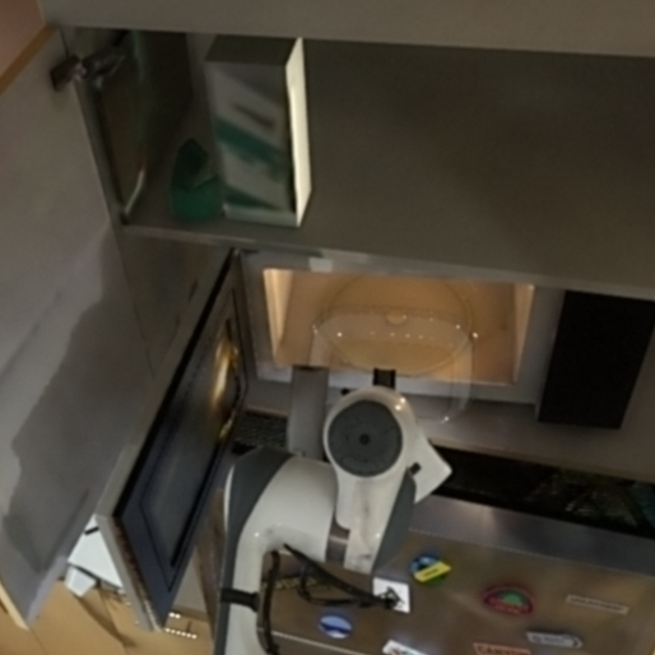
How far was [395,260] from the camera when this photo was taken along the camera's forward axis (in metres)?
1.183

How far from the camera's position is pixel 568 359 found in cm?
127.8

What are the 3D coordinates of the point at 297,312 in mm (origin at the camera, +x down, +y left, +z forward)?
(-23, 48, 1486)

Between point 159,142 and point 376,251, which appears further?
point 159,142

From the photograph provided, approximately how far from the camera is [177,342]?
44.35 inches

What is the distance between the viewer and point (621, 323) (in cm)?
121.5

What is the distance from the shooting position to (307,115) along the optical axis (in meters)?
1.366

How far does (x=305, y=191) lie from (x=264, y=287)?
145 millimetres

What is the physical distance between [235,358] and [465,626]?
61.2 centimetres

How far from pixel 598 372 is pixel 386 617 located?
59.2 cm

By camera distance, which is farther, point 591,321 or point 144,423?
point 591,321

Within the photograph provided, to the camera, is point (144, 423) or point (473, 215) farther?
point (473, 215)

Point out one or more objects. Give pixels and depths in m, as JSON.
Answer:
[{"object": "green container", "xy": [193, 163], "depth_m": 1.161}]

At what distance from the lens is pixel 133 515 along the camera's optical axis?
1013 millimetres

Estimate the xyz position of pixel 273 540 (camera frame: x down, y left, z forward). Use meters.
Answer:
(0.209, 0.055, 0.954)

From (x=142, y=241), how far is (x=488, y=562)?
66.3 cm

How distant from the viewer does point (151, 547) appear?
3.574ft

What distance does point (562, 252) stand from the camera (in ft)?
3.854
